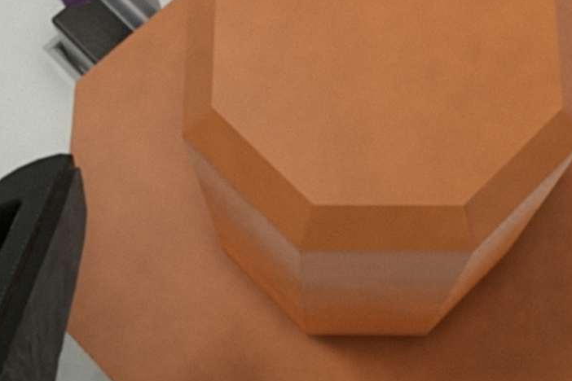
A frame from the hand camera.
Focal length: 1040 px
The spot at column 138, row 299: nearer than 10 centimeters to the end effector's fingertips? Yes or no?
yes
